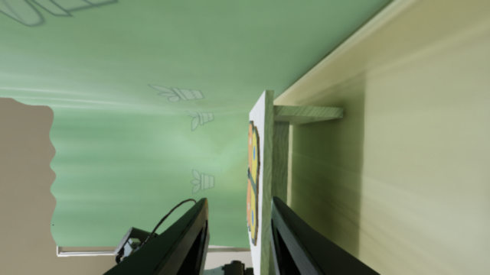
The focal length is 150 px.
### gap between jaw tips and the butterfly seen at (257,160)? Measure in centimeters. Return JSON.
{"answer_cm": 9.8}

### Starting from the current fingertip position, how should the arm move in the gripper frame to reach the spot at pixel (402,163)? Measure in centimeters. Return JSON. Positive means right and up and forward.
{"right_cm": 12.9, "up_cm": 1.2, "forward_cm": 2.8}

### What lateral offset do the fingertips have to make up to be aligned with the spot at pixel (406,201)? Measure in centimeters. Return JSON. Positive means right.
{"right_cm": 12.8}

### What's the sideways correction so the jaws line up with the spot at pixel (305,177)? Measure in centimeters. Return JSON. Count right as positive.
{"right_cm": 12.2}

